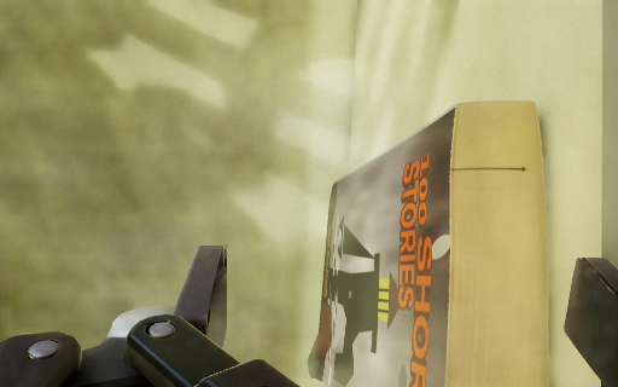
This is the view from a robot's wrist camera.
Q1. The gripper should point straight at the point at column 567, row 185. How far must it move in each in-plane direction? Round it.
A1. 0.05 m right / 0.02 m up.

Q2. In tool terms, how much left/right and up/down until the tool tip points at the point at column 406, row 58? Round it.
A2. 0.03 m right / 0.03 m up.

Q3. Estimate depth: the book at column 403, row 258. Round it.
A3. About 0.23 m.

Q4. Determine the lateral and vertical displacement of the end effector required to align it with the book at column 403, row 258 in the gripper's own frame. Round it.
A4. 0.01 m right / 0.02 m down.

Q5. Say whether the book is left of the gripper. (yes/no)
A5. No.

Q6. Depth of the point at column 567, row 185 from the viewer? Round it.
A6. About 0.18 m.

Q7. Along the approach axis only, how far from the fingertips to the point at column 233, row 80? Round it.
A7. About 0.25 m.

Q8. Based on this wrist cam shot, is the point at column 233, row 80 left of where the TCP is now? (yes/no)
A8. Yes.

